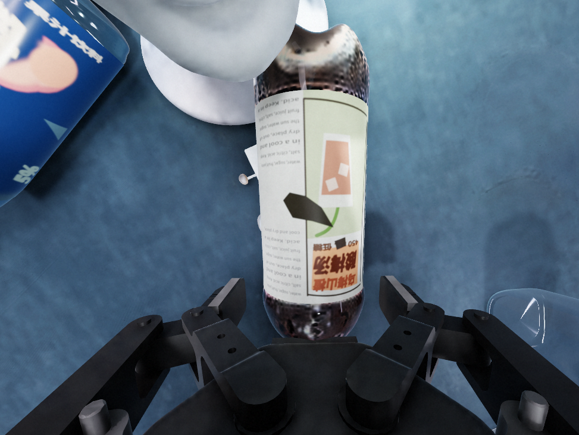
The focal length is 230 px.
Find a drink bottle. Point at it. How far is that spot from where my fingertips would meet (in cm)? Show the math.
Where the fingertips would meet: pixel (312, 289), depth ≈ 15.1 cm
Drink bottle: pixel (326, 75), depth ≈ 10.2 cm
Forward = object depth - fingertip depth = 10.2 - 15.1 = -4.9 cm
Right of the fingertips ≈ 0.7 cm
Down from the fingertips ≈ -10.5 cm
Straight-line distance = √(forward² + right² + down²) = √((-4.9)² + 0.7² + (-10.5)²) = 11.6 cm
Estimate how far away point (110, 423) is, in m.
0.059
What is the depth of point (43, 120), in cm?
14.5
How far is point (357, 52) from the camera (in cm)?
10.8
